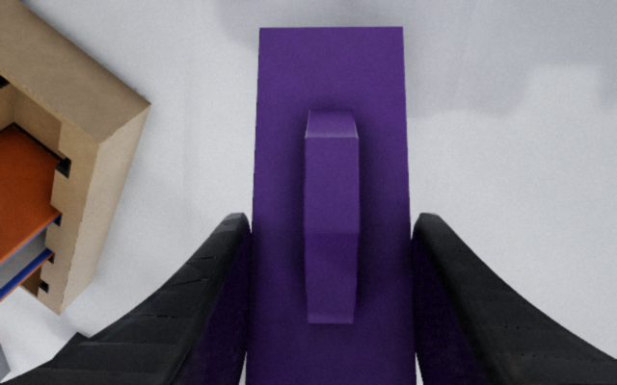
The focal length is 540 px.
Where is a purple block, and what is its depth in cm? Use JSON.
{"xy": [319, 303], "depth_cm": 10.8}
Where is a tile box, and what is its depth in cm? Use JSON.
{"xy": [89, 109], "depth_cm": 20.0}
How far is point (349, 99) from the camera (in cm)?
12.5
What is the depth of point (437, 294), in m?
0.09
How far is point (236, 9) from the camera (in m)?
0.17
